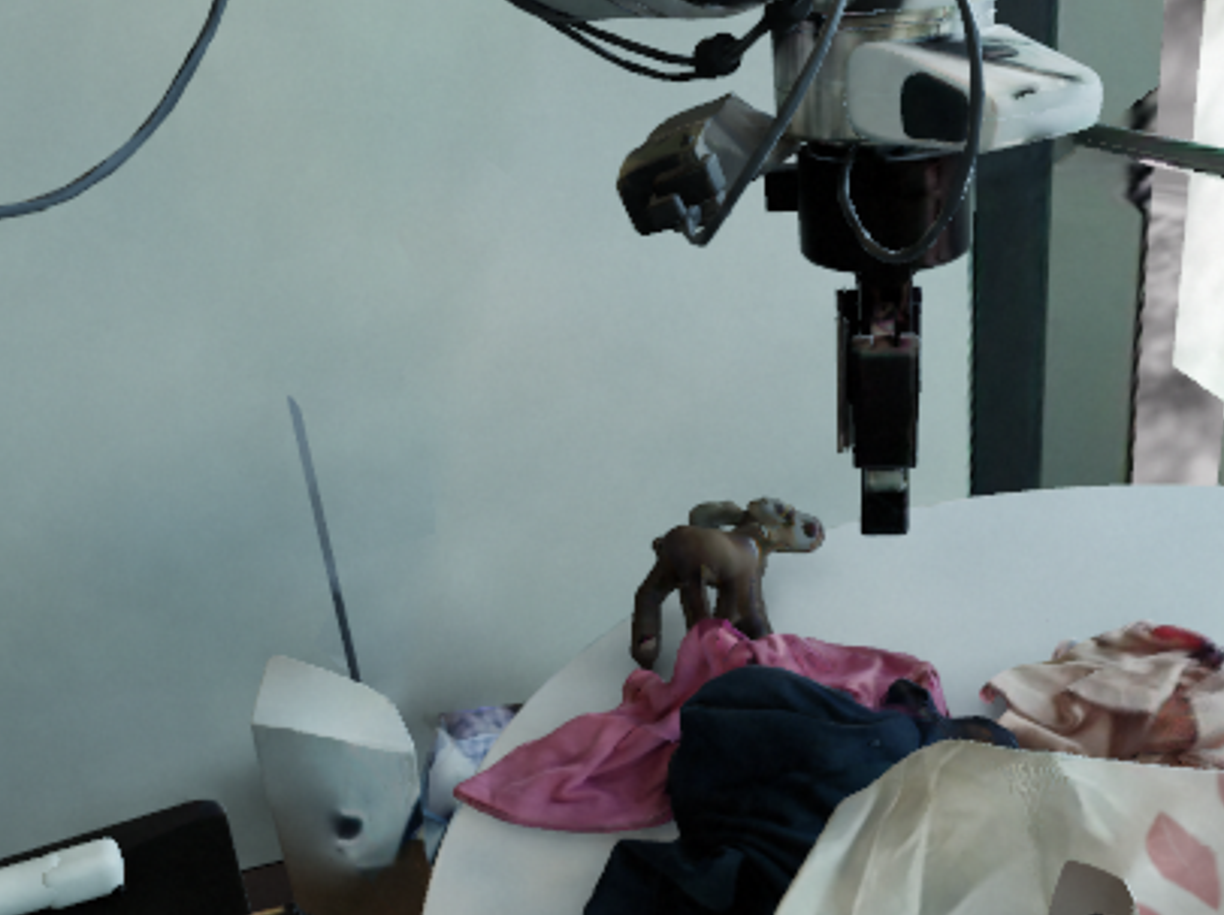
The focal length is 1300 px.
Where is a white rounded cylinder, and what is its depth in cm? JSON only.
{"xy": [74, 886], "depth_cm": 72.9}
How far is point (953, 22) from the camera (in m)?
0.495
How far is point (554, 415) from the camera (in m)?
1.833
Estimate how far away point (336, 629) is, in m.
1.868
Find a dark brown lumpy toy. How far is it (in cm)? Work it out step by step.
Pixel: (766, 529)
Edge pixels: (653, 551), (767, 615)
Size in the image = sqrt((767 - 653)^2 + (615 - 551)^2) = 131 px
Physical size ≈ 10.1 cm
Depth = focal length * physical size / size in the image = 1300 * 10.1 / 131 = 100.2 cm
